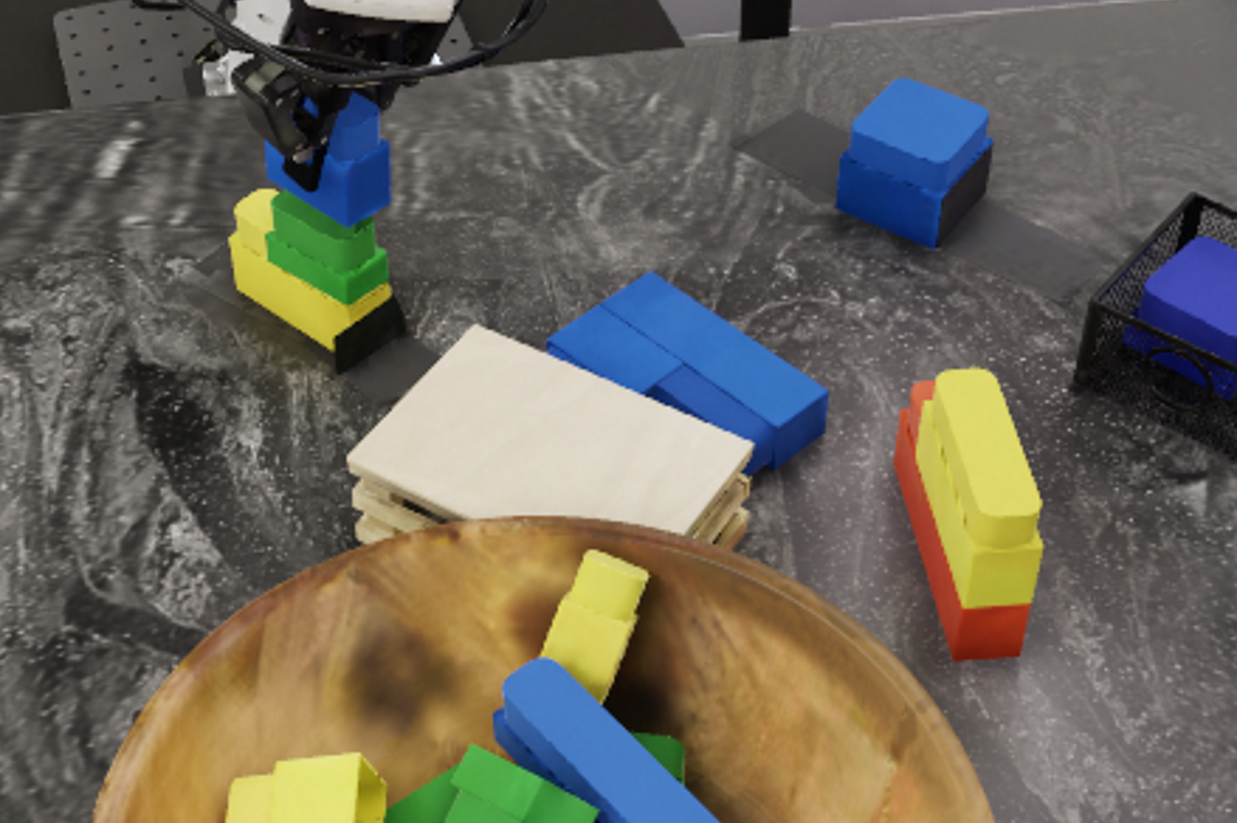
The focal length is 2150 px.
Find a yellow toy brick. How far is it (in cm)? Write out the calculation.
Pixel: (998, 508)
Edge pixels: (944, 372), (1016, 602)
Size in pixels = √((1016 - 944)² + (602 - 372)²) = 241 px
Real size ≈ 10.9 cm
Depth = focal length × real size / size in pixels = 2150 × 10.9 / 241 = 97.2 cm
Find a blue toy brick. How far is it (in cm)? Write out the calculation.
Pixel: (911, 133)
Edge pixels: (891, 230), (943, 91)
Size in pixels = √((943 - 891)² + (230 - 91)²) = 148 px
Real size ≈ 8.4 cm
Depth = focal length × real size / size in pixels = 2150 × 8.4 / 148 = 122.0 cm
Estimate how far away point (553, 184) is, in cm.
126.8
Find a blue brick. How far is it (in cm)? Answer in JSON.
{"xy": [353, 153], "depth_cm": 108.2}
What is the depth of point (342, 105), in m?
1.052
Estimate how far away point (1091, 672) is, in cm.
98.6
